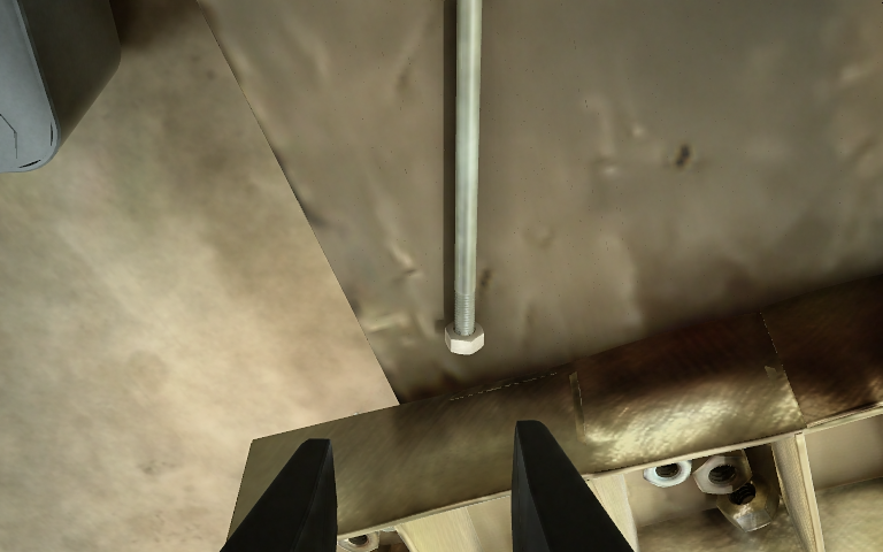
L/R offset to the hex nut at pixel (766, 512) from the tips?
From here, 8.5 centimeters to the right.

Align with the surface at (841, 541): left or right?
Right, that's it.

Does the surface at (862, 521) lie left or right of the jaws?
Right!

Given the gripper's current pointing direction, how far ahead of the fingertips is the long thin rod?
Roughly 9.4 centimeters.

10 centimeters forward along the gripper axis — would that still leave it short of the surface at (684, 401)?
no

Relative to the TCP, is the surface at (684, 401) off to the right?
yes

